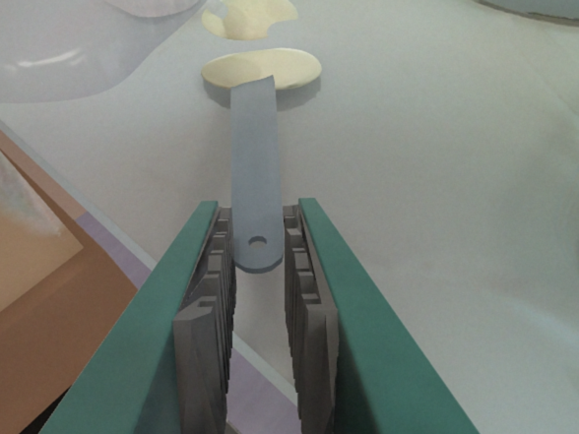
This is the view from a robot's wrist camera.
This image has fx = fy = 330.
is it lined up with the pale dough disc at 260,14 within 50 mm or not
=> no
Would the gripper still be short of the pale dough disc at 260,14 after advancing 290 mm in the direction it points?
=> no
